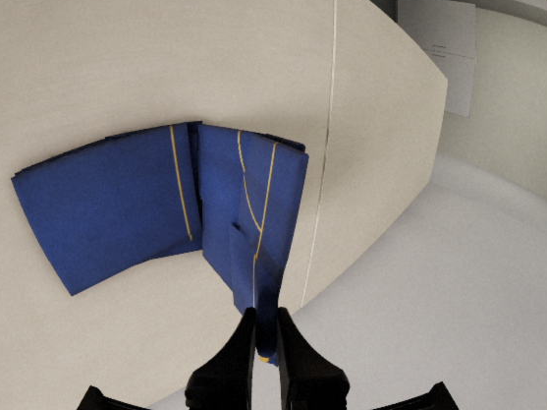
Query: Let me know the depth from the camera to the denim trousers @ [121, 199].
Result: 177mm
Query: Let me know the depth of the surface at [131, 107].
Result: 171mm
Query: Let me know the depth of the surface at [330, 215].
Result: 494mm
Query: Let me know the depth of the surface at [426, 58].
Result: 678mm
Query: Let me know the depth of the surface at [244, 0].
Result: 194mm
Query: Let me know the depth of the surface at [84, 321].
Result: 195mm
